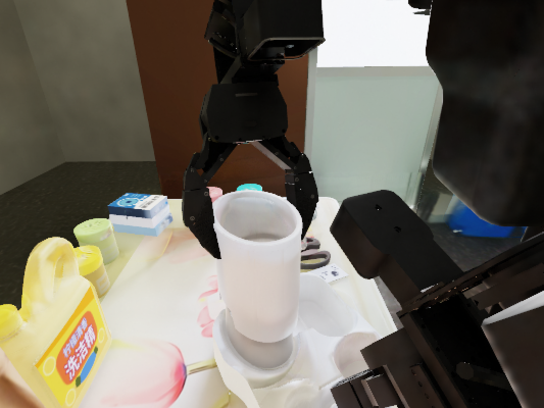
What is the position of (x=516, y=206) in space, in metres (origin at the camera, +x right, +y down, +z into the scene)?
(0.257, 0.003, 0.320)

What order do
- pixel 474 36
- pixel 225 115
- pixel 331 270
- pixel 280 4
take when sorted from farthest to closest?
pixel 331 270 > pixel 474 36 > pixel 225 115 > pixel 280 4

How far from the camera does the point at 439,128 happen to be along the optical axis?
42.6 centimetres

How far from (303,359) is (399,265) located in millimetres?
243

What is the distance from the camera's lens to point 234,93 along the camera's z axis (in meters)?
0.279

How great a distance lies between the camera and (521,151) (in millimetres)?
298

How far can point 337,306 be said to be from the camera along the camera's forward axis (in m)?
0.458

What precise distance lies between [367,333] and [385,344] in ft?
0.763

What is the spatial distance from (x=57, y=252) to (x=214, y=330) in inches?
8.37

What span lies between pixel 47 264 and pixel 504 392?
0.411 m

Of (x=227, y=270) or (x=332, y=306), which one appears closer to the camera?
(x=227, y=270)

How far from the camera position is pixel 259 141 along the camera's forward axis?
12.15 inches

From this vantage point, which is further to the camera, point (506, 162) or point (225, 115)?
point (506, 162)

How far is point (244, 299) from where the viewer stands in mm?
305

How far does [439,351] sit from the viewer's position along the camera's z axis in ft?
0.517

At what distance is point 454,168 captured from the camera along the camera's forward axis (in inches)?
15.35

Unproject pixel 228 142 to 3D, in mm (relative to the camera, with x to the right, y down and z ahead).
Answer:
(-42, -58, 283)

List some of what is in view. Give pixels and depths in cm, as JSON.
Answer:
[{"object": "white container", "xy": [258, 232], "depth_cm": 39.6}, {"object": "blue white box", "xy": [146, 221], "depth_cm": 66.5}]
